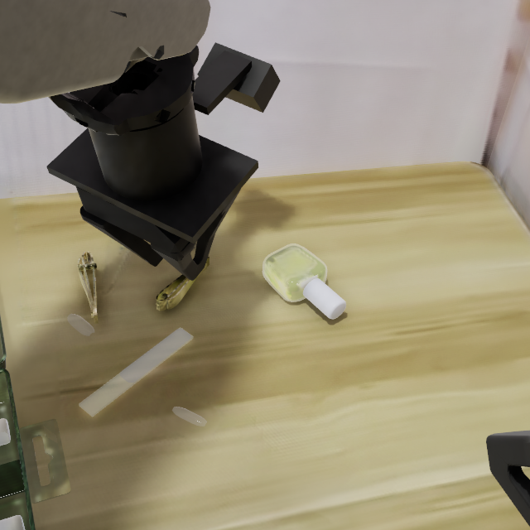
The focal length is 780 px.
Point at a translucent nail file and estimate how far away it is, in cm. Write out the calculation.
Pixel: (115, 385)
Edge pixels: (85, 410), (187, 332)
Apparent size = √((187 - 85)² + (410 - 332)²) = 128 px
Physical size ≈ 8.4 cm
Depth = focal length × physical size / apparent size = 780 × 8.4 / 128 = 51.2 cm
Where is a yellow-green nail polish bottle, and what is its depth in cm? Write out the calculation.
Pixel: (300, 262)
Edge pixels: (272, 288), (314, 255)
Apparent size = √((314 - 272)² + (288 - 255)²) = 53 px
Physical size ≈ 3.8 cm
Depth = focal length × physical size / apparent size = 780 × 3.8 / 53 = 55.9 cm
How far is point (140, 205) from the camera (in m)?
0.432
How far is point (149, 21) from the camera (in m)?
0.310
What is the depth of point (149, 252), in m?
0.517
